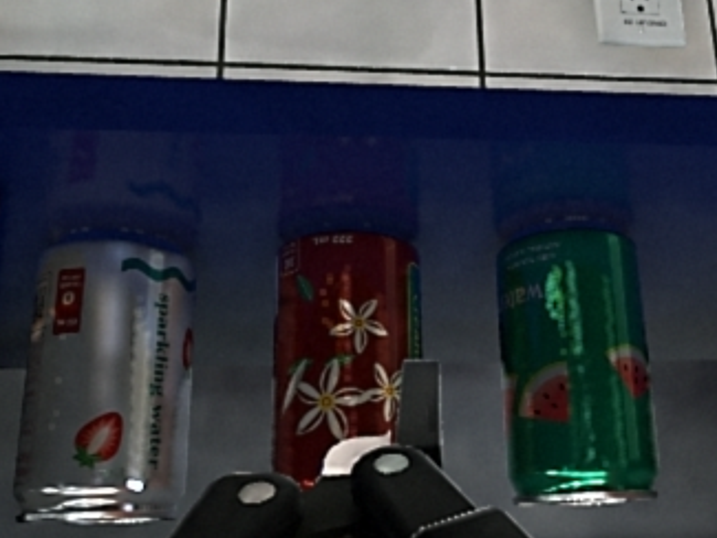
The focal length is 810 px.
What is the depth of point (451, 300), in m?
0.414
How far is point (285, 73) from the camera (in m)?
0.628
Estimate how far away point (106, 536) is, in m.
0.505
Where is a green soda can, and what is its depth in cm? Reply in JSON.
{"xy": [550, 320], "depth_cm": 29.6}
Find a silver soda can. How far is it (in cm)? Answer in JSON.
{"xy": [115, 360], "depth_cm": 28.5}
